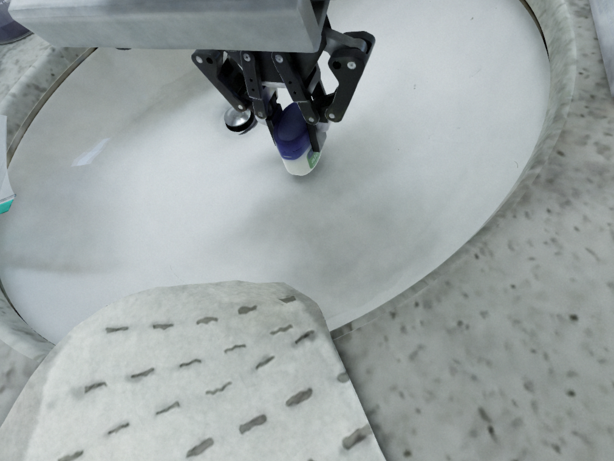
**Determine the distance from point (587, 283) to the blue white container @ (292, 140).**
19.9 cm

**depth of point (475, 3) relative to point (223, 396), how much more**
13.0 cm

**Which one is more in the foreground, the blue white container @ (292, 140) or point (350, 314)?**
Point (350, 314)

